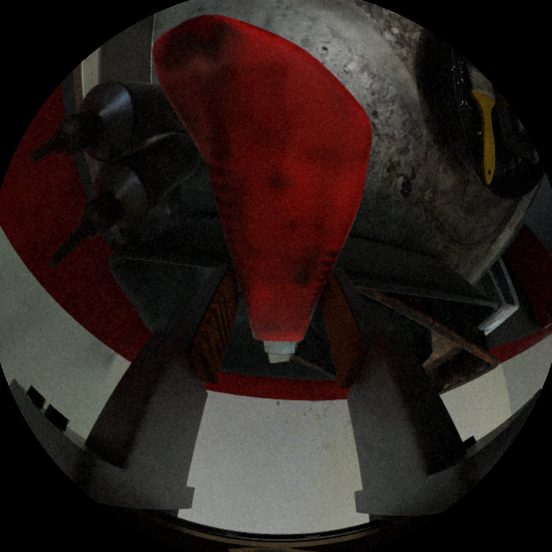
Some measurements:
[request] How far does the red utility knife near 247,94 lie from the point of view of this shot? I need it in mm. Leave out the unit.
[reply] 21
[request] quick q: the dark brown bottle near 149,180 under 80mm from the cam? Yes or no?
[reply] No.
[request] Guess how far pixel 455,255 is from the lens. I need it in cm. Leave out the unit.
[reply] 27.5
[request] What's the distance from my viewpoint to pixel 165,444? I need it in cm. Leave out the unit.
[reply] 2.1
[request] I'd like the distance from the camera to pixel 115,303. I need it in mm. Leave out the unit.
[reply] 211
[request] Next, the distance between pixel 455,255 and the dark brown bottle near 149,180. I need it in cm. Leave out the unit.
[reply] 47.5
